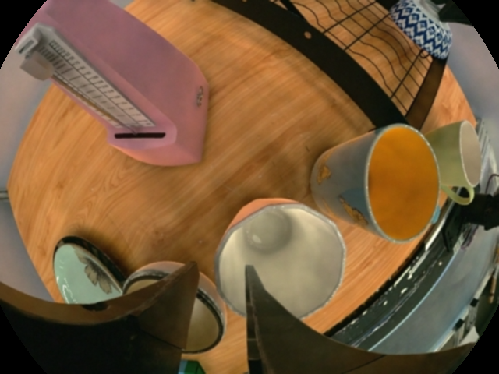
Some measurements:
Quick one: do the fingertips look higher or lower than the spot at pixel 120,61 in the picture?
Lower
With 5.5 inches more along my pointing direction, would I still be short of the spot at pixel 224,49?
Yes
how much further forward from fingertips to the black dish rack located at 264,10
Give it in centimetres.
17.7 centimetres
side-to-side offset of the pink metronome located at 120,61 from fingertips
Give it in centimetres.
5.2 centimetres to the left
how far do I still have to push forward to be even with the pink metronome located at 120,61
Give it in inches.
1.3 inches
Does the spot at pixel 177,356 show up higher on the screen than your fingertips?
No
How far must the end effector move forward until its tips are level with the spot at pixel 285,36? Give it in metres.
0.181 metres
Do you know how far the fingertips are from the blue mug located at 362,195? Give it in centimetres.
9.5 centimetres
